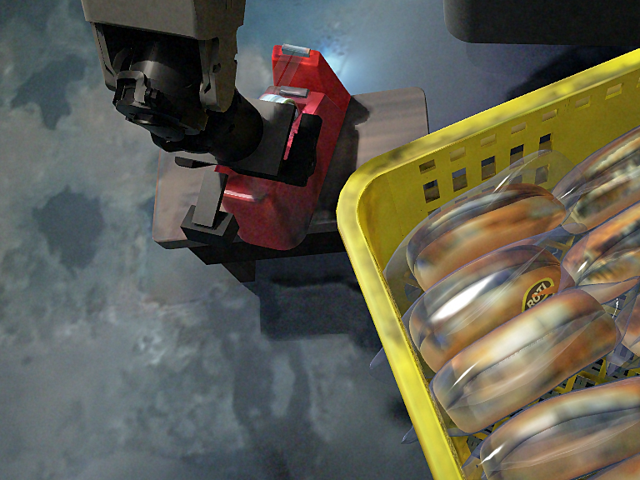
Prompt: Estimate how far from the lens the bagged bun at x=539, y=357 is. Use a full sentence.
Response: The scene depth at the bagged bun at x=539, y=357 is 0.472 metres.

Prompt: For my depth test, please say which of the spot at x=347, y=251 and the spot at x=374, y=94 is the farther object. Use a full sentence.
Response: Of the spot at x=347, y=251 and the spot at x=374, y=94, the more remote from the camera is the spot at x=374, y=94.

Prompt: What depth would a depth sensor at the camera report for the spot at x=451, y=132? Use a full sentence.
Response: In camera coordinates, the spot at x=451, y=132 has a depth of 0.500 metres.

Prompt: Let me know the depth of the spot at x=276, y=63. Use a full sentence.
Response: The photo places the spot at x=276, y=63 at a depth of 0.703 metres.

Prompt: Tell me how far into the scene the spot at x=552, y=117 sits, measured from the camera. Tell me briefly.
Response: The spot at x=552, y=117 is at a depth of 0.519 metres.

